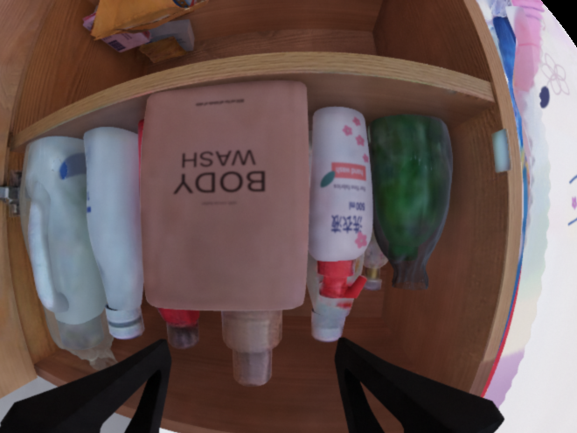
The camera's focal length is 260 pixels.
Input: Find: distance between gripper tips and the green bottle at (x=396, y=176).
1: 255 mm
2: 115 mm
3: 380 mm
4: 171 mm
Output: 4
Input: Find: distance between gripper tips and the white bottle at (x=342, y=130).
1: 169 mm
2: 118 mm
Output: 1
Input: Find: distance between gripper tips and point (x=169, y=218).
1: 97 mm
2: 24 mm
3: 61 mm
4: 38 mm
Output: 1
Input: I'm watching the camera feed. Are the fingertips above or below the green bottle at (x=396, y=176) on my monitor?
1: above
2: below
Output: 2
